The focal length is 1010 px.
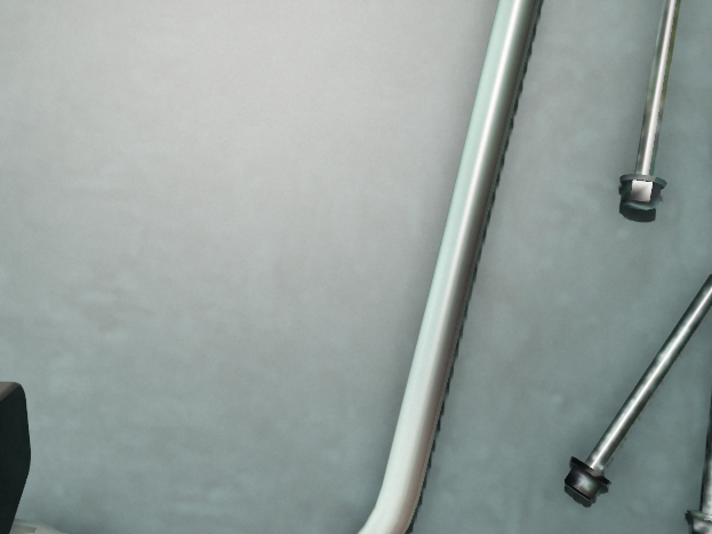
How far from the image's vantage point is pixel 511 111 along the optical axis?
0.237 meters

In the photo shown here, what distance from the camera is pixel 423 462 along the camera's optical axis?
23.1cm

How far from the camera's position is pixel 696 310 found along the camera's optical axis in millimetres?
236

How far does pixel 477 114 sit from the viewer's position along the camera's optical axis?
0.773 feet

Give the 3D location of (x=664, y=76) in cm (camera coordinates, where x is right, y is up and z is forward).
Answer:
(7.2, 4.5, 23.9)

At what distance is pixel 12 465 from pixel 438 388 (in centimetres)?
14.1

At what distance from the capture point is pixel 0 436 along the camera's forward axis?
98 millimetres

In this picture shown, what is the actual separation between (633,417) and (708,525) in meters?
0.028

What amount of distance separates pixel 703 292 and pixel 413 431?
0.075 meters

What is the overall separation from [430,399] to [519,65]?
0.263 feet

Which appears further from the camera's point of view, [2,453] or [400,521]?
[400,521]

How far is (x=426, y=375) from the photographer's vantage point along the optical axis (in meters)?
0.231

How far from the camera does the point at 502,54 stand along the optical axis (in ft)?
0.771

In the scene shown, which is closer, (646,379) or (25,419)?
(25,419)

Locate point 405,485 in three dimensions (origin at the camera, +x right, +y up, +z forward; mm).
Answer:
(11, -50, 229)

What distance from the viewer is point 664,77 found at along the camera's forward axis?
0.783ft

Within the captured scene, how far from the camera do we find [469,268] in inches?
9.18

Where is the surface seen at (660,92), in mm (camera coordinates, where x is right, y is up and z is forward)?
(71, 41, 238)

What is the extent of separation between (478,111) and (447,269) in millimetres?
38

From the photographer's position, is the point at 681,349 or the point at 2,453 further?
the point at 681,349
